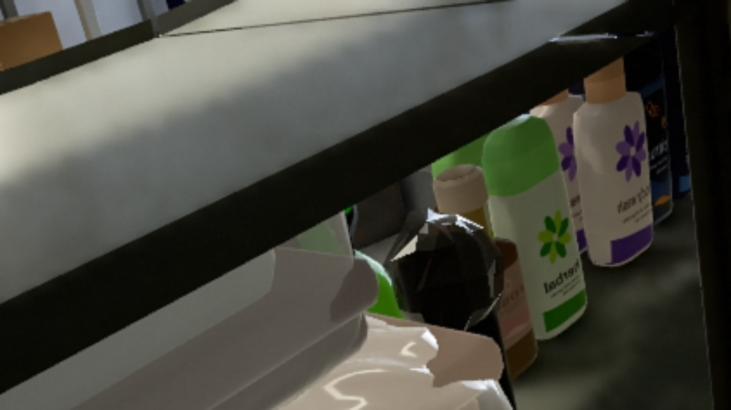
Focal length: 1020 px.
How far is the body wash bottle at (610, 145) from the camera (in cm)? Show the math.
Real span ≈ 13.7 cm
Opposite edges: (605, 81), (620, 264)
Span in pixels = √((620 − 605)² + (264 − 81)²) = 184 px
Distance from the camera = focal length × real span ÷ span in pixels = 1020 × 13.7 ÷ 184 = 75.9 cm
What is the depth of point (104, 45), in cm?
51.3
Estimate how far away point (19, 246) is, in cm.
21.2
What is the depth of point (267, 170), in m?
0.223
